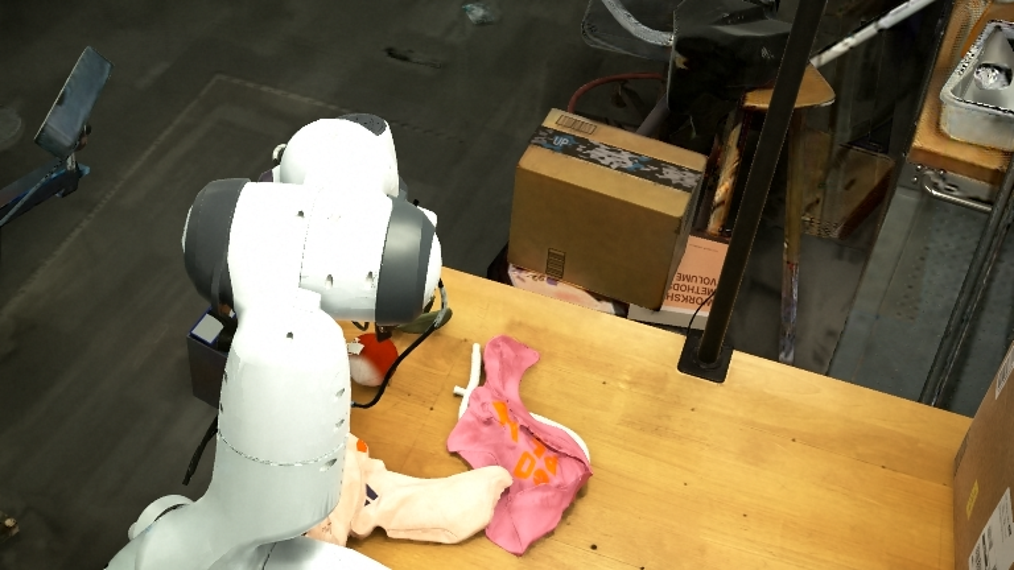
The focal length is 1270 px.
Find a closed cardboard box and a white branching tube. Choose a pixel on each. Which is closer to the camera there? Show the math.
Closed cardboard box: at (577, 226), depth ≈ 246.4 cm
White branching tube: at (477, 352), depth ≈ 193.6 cm
Depths: 193.6 < 246.4
Closer to the camera: white branching tube
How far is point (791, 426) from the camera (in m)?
1.905
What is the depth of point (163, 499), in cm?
151.5
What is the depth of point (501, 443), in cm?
177.0
